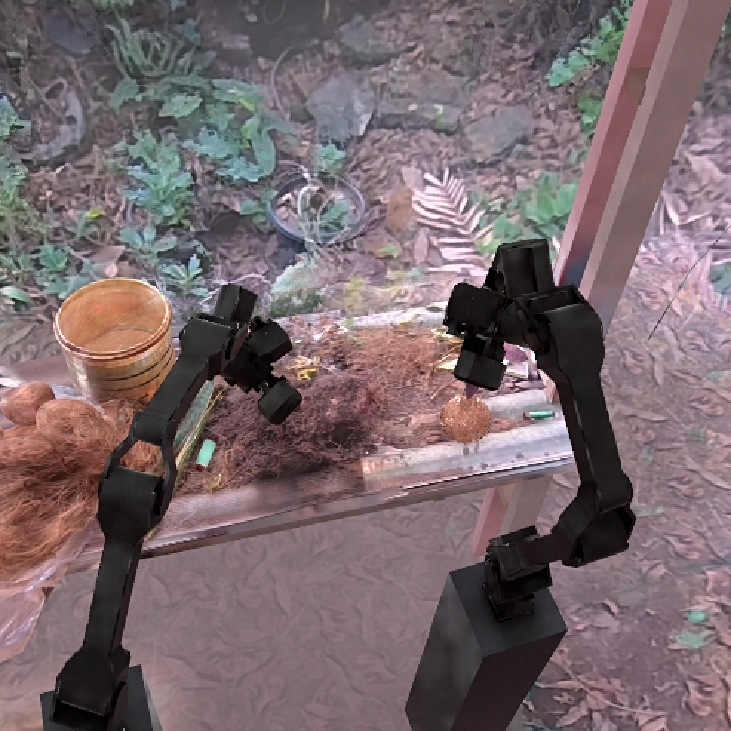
the brown coir ball located at [470, 420] distance to camera (centimetres) = 154
point [123, 613] camera distance (centimetres) = 118
nearer the camera, point [321, 368] or point [226, 361] = point [226, 361]
point [378, 395] camera range (centimetres) = 162
